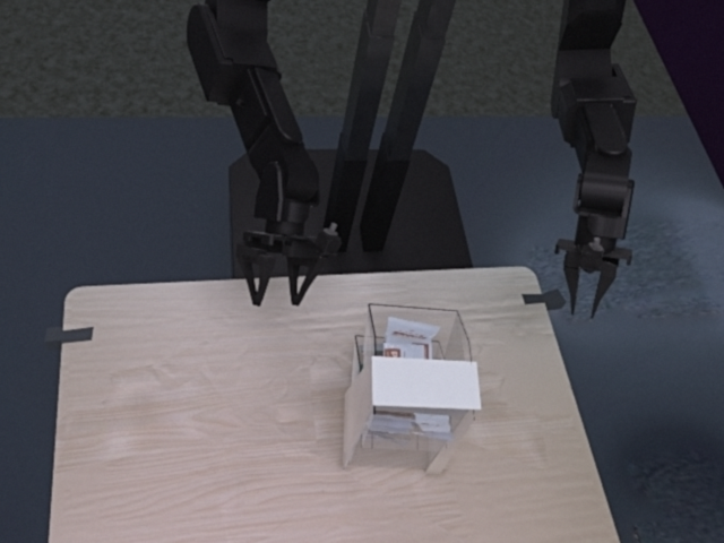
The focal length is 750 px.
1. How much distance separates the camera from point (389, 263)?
6.2 ft.
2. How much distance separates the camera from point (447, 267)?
6.3 ft.
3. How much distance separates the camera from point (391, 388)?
3.0 ft.
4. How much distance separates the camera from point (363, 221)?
6.2 ft.
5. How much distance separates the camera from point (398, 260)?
6.2 ft.
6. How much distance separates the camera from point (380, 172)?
5.5 ft.
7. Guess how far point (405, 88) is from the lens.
4.8 ft.
